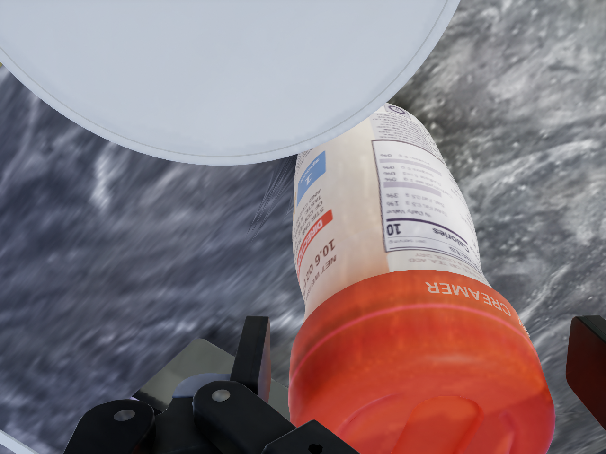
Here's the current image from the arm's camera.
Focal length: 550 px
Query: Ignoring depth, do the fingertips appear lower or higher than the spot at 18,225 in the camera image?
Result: In the camera image, the fingertips appear lower than the spot at 18,225.
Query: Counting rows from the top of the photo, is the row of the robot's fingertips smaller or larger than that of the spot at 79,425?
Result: The row number is smaller for the robot's fingertips.
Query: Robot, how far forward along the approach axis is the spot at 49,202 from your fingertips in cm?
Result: About 14.2 centimetres.
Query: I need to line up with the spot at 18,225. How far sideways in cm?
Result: Best guess: 19.7 centimetres to the left.
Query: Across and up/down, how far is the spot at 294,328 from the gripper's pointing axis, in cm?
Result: The gripper should go 4.0 centimetres to the left and 8.5 centimetres down.
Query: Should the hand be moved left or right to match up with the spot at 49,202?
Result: left
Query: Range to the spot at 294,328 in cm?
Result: I'd estimate 35.8 centimetres.
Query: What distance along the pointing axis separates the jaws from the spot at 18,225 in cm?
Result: 14.7 centimetres forward.
